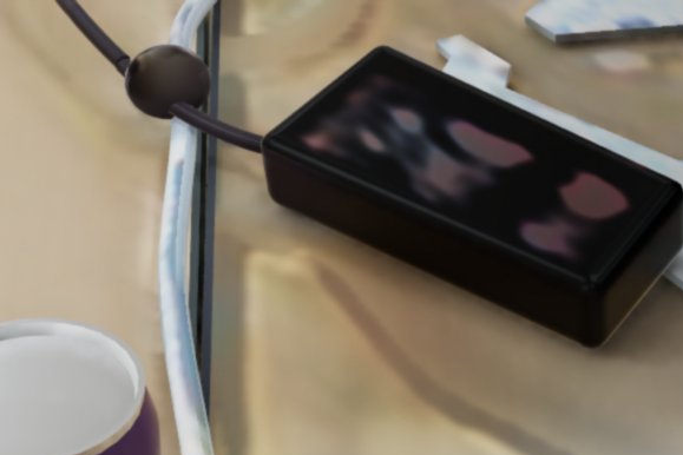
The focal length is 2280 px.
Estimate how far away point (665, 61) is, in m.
0.835
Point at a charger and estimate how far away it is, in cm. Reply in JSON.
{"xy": [503, 175], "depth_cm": 71.4}
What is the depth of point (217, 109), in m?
0.806
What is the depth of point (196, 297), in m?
0.726
